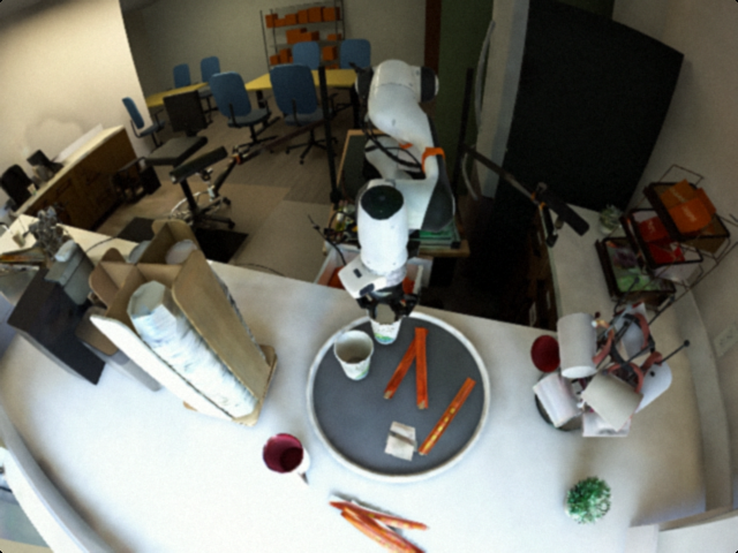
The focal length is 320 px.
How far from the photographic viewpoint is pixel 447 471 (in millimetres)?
608

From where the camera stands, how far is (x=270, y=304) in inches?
36.90

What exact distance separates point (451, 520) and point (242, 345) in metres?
0.592

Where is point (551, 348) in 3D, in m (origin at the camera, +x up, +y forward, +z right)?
(-0.182, 0.695, 0.461)

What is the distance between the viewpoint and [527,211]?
151.2 centimetres

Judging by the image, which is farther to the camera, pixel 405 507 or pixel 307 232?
pixel 307 232

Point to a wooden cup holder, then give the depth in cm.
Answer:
[225, 334], 53.7 cm

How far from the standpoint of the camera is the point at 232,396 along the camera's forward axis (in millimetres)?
591

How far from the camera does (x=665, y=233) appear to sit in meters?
0.779

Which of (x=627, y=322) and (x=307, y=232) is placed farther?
(x=307, y=232)

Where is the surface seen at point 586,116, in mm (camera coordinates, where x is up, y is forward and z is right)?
(706, 1045, 960)

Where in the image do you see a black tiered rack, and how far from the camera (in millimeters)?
[624,271], 960 millimeters

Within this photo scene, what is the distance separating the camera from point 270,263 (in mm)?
2261

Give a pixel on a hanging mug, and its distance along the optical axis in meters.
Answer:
(604, 398), 0.436 meters

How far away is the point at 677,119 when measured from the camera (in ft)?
2.657

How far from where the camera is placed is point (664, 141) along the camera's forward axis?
0.936 metres

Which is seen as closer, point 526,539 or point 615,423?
point 615,423

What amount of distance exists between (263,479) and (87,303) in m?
0.751

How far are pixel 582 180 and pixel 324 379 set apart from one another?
1473mm

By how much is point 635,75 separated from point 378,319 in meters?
1.468

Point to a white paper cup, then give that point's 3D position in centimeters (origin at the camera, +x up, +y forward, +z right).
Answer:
(359, 353), at (-19.0, 76.9, -2.4)
